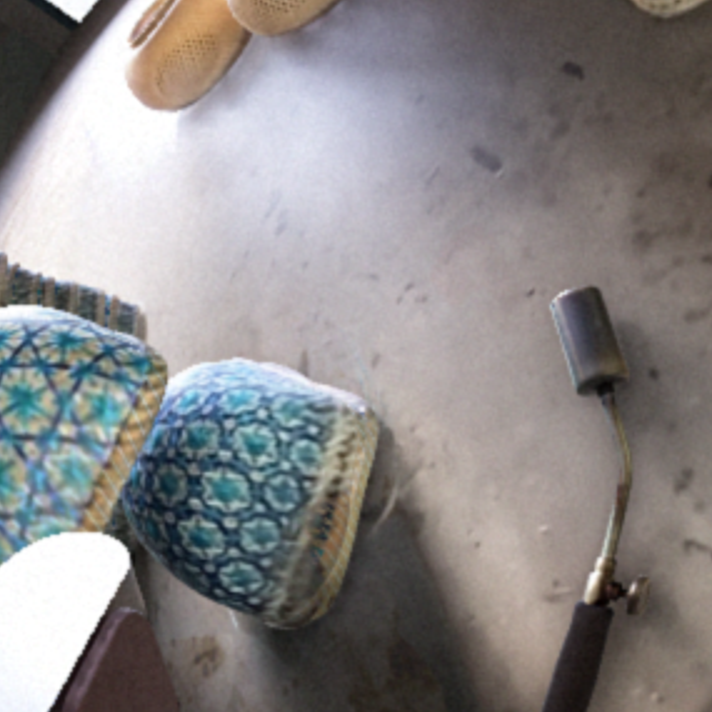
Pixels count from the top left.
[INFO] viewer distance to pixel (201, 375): 53.0 centimeters.
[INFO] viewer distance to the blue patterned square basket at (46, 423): 33.2 centimeters.
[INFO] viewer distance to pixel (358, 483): 52.6 centimeters.
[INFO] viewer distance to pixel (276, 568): 48.2 centimeters.
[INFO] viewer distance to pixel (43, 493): 32.9 centimeters.
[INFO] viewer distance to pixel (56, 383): 33.9 centimeters.
